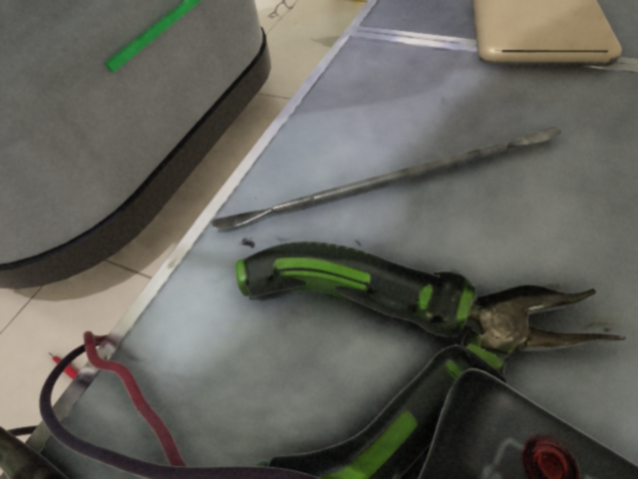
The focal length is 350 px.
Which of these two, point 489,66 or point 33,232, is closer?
point 489,66

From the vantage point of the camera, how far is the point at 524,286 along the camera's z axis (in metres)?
0.113

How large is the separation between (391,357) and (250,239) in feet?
0.239

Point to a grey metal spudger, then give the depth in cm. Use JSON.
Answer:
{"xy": [489, 149], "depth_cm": 15.5}

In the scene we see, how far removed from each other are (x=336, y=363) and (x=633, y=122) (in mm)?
178

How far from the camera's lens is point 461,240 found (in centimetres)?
13.5

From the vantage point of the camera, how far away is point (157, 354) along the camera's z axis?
122mm

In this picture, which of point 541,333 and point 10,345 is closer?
point 541,333

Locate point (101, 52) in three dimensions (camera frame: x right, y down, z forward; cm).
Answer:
(-20.8, -17.9, 33.0)

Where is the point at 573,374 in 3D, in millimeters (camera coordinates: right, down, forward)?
(78, 41, 105)

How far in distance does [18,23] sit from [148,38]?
0.347ft

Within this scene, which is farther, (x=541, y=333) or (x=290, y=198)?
(x=290, y=198)

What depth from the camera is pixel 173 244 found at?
480 millimetres

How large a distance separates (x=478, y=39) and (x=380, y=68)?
0.200 ft

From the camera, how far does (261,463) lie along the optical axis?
0.089 m

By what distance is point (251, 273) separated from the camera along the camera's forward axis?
0.121m

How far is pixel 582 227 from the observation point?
13.3 centimetres

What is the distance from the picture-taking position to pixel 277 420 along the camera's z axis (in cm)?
10.7
